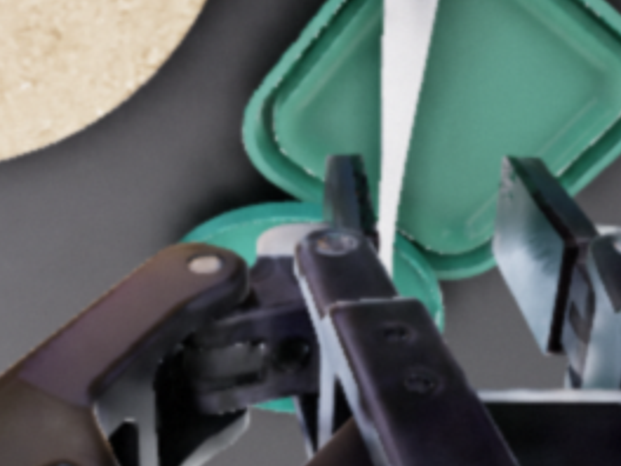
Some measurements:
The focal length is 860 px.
horizontal and vertical fingertip correction for pixel (241, 450) = 0.045 meters left, 0.142 meters down.
remaining gripper advance to pixel (241, 450) = 0.093 meters.
side offset from the gripper to pixel (452, 147) = 0.018 meters right.
depth at pixel (452, 147) = 0.234 meters.
